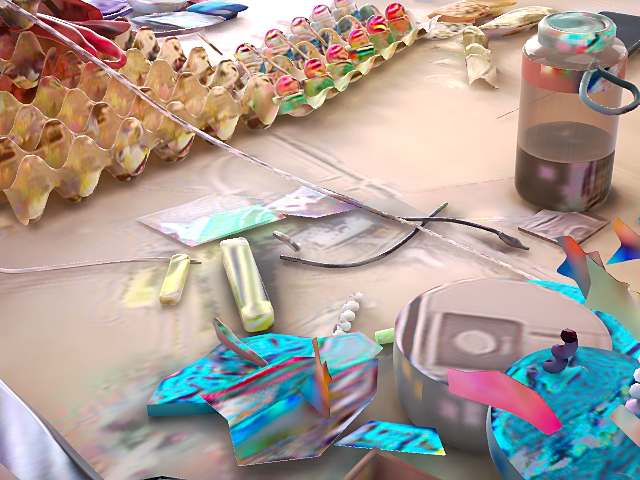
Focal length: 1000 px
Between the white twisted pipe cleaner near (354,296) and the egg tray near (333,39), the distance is 51.1 centimeters.
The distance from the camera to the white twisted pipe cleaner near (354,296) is 72.4 centimeters.
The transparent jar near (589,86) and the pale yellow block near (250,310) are 31.0 centimeters apart.
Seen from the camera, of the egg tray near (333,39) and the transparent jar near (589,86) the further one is the egg tray.
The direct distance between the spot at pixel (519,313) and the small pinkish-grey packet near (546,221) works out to 18.8 centimeters.
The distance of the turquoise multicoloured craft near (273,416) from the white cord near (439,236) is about 25.2 centimeters.
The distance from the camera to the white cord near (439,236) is 79.7 centimeters.
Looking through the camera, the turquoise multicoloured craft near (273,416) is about 60.5 centimeters away.
